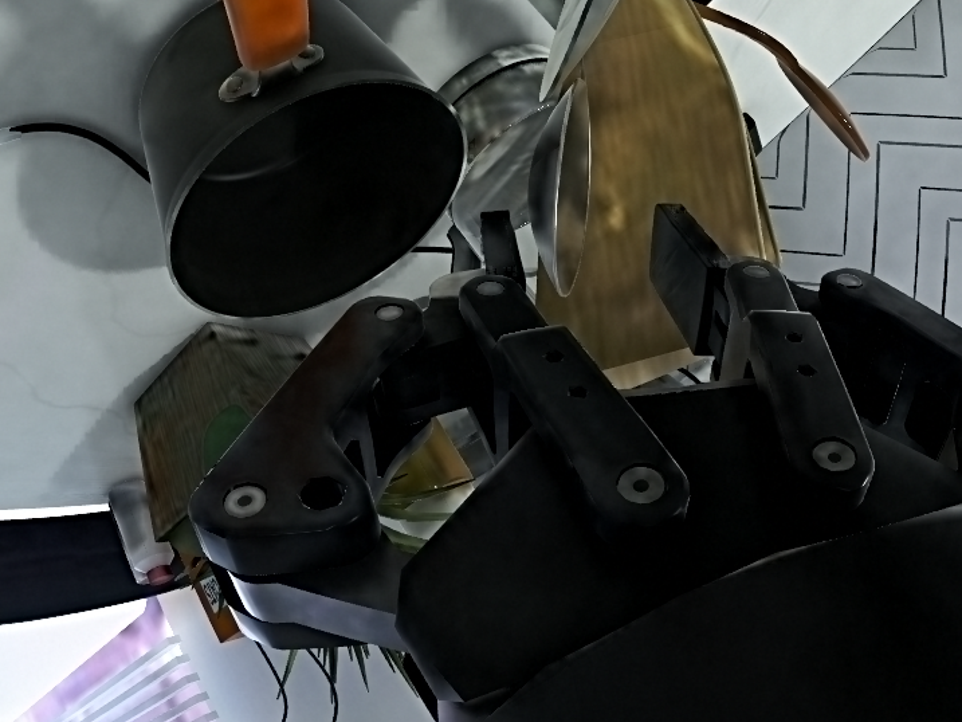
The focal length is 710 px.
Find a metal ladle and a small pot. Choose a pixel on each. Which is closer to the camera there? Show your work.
Metal ladle: at (561, 146), depth ≈ 19.2 cm
Small pot: at (299, 118), depth ≈ 44.6 cm
Depths: 19.2 < 44.6
Closer: metal ladle
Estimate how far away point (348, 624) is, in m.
0.081
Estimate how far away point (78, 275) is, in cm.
44.3
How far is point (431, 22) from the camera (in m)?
0.444
